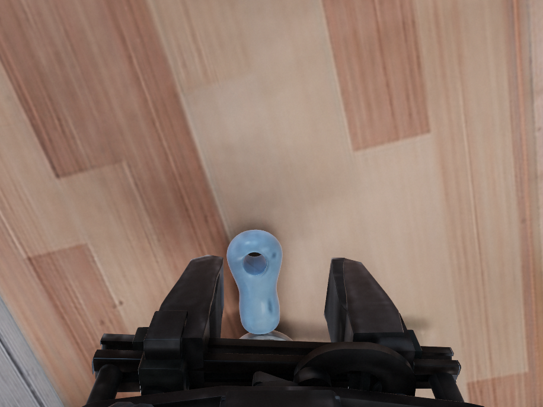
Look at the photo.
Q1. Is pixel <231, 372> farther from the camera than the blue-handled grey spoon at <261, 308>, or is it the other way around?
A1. The blue-handled grey spoon at <261, 308>.

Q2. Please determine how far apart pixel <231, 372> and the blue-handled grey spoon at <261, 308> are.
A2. 7.3 cm.

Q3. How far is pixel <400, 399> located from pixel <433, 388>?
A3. 1.9 cm.

